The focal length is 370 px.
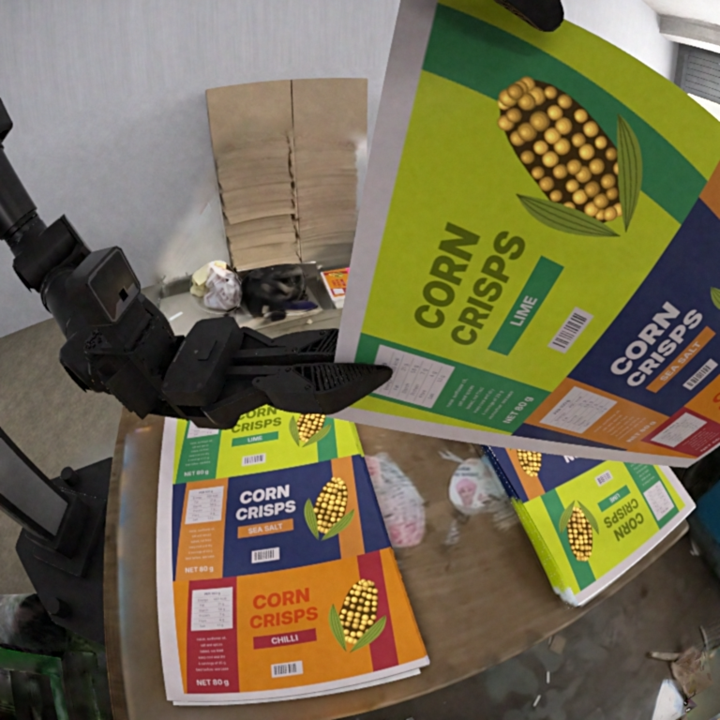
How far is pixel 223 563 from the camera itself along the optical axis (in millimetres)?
398

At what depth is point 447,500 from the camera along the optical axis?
1.631 feet

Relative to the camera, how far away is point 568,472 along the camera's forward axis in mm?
477

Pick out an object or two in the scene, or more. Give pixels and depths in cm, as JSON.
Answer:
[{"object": "white plastic bag", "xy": [222, 298], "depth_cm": 198.2}, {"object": "colourful printed sheet", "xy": [315, 582], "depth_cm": 38.9}]

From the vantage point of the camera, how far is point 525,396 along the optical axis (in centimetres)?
25.9

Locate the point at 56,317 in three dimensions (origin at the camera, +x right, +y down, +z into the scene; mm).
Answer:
(-401, -56, 364)

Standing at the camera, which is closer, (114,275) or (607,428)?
(114,275)

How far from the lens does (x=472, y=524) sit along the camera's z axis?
46.7cm

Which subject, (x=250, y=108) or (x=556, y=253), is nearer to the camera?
(x=556, y=253)

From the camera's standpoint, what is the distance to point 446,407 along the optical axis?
0.283 meters

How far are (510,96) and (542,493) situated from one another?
19.56 inches

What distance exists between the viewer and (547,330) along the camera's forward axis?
206mm

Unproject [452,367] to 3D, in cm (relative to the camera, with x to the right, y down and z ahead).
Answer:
(6.3, 0.5, 24.6)

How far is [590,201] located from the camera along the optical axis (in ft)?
0.455

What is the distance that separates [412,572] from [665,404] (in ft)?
1.173

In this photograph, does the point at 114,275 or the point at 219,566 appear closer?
the point at 114,275

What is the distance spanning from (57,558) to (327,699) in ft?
2.982

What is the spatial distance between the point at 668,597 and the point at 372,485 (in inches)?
54.94
